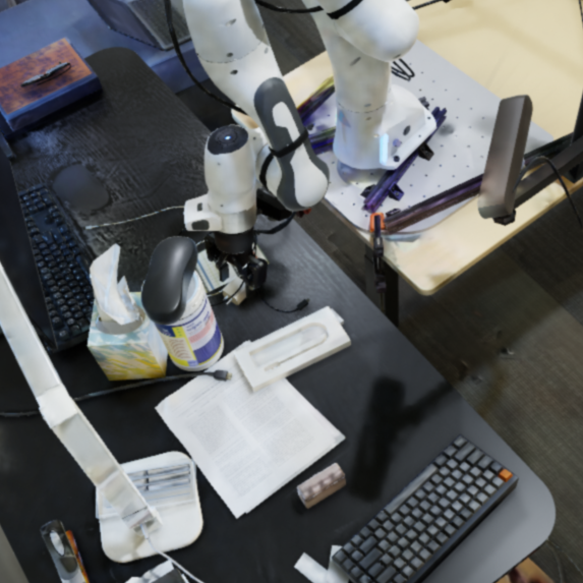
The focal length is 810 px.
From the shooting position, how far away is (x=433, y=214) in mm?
1643

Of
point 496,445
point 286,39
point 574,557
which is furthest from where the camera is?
point 286,39

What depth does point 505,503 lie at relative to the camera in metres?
1.327

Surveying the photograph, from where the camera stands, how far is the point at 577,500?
6.686 feet

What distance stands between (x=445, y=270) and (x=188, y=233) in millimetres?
549

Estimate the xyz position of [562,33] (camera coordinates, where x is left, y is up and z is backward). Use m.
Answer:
(-0.630, 0.600, -1.912)

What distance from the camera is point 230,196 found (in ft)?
4.611

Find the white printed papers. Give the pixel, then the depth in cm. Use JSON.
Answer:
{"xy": [221, 430], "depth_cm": 146.1}

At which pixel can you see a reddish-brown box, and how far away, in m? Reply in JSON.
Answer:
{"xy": [5, 89], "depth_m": 2.003}

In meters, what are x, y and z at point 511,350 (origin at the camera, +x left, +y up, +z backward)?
(-0.627, -0.169, -2.305)

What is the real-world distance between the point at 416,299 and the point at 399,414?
3.400 feet

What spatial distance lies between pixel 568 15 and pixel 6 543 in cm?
181.7

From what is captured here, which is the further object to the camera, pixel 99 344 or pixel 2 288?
pixel 99 344

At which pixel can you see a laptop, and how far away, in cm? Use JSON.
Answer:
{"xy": [131, 22], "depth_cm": 255.7}

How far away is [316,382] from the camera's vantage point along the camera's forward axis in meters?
1.499

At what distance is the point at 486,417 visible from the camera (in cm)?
219.7

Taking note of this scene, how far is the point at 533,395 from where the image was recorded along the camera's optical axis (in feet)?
7.277

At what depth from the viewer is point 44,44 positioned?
2642 mm

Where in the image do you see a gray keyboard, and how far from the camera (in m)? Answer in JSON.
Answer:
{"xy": [414, 552], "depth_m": 1.254}

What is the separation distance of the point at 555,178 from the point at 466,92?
78.4 centimetres

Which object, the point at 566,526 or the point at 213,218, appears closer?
the point at 213,218

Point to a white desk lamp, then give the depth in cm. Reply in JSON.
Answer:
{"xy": [186, 521], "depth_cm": 136.3}
